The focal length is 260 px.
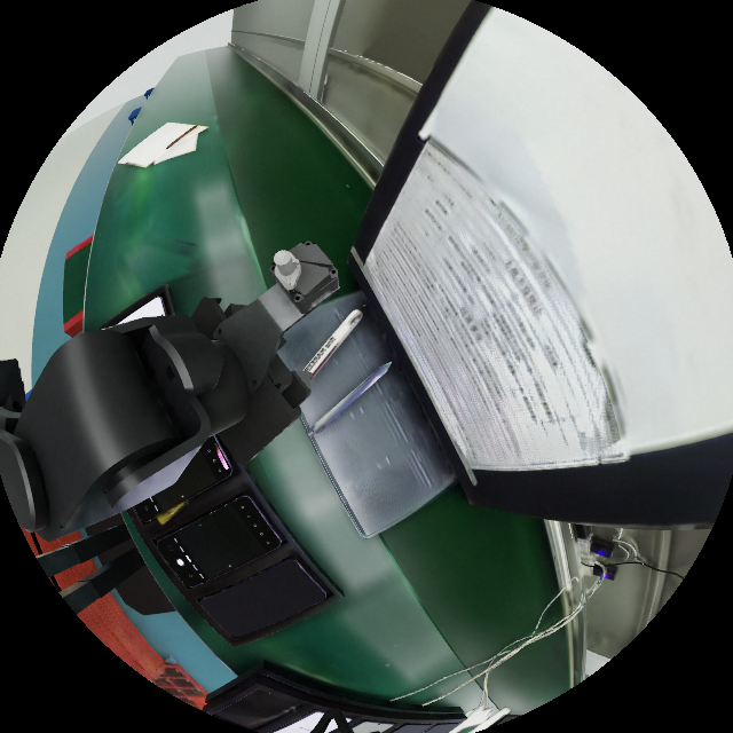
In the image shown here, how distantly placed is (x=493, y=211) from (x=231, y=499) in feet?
1.259

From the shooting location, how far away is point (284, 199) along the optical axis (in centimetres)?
41.5

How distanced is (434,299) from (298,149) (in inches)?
22.48

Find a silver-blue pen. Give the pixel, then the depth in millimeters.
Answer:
(375,377), 340 millimeters

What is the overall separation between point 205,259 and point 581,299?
0.467 m

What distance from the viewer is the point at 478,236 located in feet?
0.553

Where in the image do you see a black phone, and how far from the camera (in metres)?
(195, 543), 0.220 metres

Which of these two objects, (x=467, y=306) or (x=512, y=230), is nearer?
(x=512, y=230)

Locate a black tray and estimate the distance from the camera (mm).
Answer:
[237, 483], 260 mm

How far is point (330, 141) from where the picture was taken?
1.684 ft

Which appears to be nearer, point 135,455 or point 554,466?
point 135,455

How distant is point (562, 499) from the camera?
170mm

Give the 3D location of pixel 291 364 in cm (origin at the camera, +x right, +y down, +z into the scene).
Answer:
(-9.6, -0.2, 32.8)

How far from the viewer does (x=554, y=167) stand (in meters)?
0.093

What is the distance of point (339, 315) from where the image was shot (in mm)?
365

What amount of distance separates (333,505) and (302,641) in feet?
0.785

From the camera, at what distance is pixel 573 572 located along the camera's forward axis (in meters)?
0.313

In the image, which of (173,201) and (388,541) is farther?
(173,201)

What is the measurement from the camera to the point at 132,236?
316 millimetres

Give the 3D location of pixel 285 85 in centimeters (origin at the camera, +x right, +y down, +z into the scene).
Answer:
(-32.7, -114.0, 58.7)
